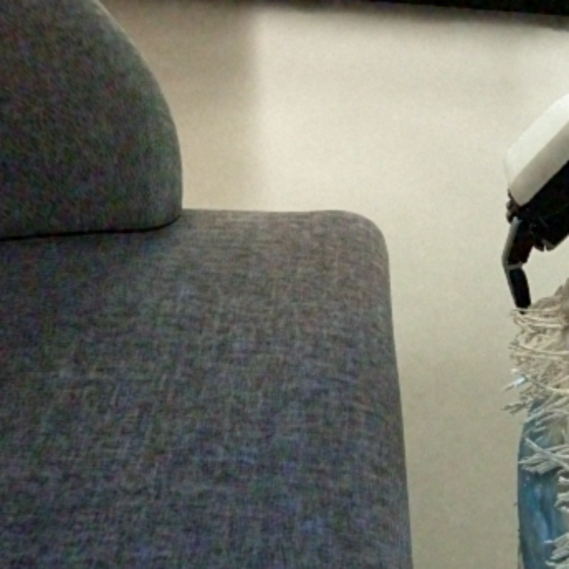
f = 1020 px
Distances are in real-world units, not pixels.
Point column 154, row 121 and point column 354, row 420 sit about 338 millimetres from each other.
Point column 166, row 407 and point column 457, row 533 sit about 563 millimetres from each other.
Point column 258, row 182 and point column 295, row 296 sit about 1042 millimetres from each other.
The z-distance from the camera to point column 154, row 121 is 873 millimetres.
The offset in depth of point column 258, row 182 relative to point column 58, row 467 is 1177 millimetres.
The difference in camera distance, point column 457, row 533 minus point column 354, row 420, is 457 millimetres.
